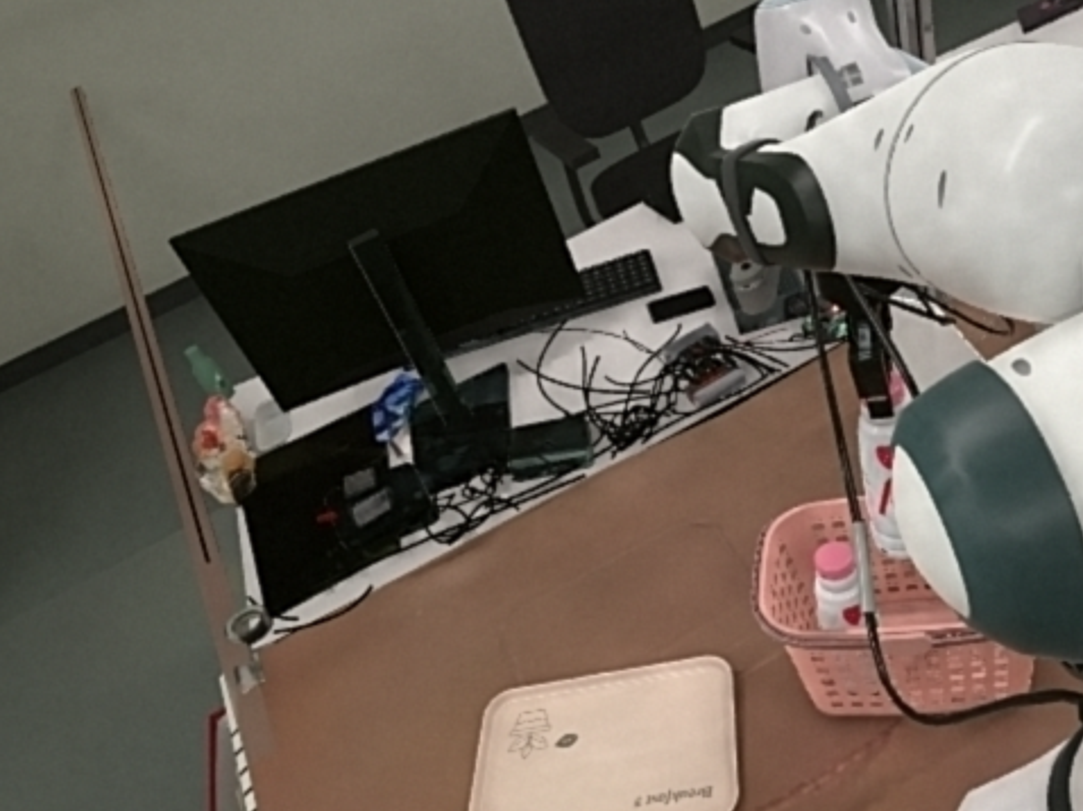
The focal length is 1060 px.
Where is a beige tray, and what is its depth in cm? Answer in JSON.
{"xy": [567, 750], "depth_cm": 121.5}
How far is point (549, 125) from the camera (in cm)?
259.3
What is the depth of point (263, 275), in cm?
155.0
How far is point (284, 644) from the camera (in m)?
1.47
